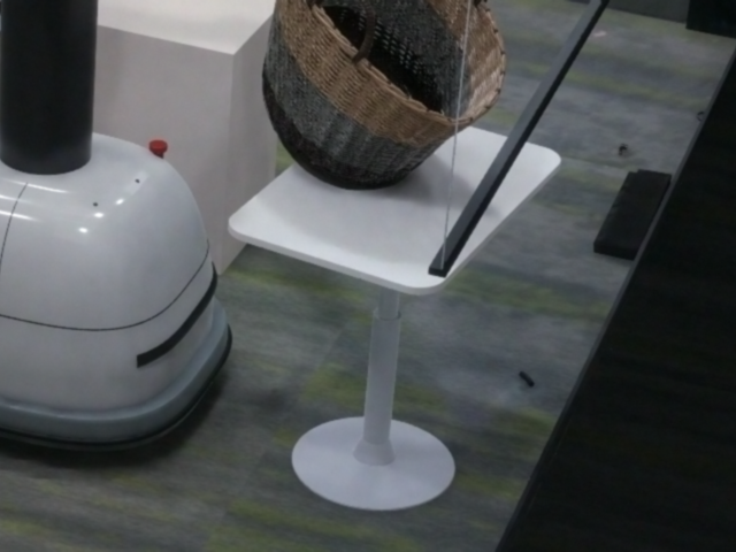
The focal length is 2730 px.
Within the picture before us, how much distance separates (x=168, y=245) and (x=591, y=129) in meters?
1.649

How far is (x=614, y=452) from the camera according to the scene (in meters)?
5.098

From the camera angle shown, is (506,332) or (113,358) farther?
(506,332)

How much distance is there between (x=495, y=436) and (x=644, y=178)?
1.068 metres

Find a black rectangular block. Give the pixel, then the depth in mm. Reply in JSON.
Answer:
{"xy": [634, 194], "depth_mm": 5915}

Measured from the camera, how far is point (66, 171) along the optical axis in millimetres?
4882

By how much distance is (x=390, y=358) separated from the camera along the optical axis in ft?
15.952

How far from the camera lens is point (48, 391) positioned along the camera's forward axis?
485.3 cm

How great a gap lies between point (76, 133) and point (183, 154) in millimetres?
605

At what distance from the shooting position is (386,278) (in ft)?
14.592

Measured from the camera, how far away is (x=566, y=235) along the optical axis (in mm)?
5814

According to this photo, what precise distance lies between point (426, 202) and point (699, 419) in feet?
2.813

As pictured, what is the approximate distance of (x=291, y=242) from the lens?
14.859ft

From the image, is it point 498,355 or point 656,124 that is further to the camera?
point 656,124

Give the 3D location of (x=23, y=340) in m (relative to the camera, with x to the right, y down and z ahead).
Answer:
(-0.608, 0.115, 4.822)

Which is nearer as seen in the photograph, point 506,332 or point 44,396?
point 44,396

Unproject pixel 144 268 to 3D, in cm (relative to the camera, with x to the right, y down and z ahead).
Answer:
(-39.5, -1.3, 482.3)

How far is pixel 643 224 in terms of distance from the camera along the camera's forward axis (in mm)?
5807
